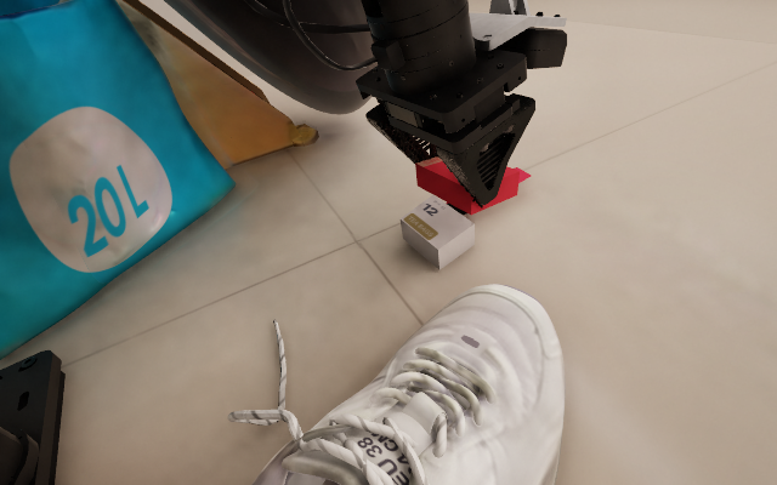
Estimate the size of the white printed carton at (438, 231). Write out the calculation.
Physical span ~ 6.2 cm
Edges: (412, 208), (463, 253)
Span in pixels = sqrt((463 - 412)**2 + (253 - 208)**2) = 68 px
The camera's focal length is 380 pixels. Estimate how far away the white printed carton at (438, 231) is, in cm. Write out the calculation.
Distance from the camera = focal length * physical span / span in pixels = 380 * 6.2 / 68 = 34.6 cm
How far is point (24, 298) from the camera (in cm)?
32.0
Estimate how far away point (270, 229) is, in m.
0.423
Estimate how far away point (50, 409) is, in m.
0.260
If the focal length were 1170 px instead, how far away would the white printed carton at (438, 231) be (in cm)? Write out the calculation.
Distance from the camera = focal length * physical span / span in pixels = 1170 * 6.2 / 68 = 106.7 cm
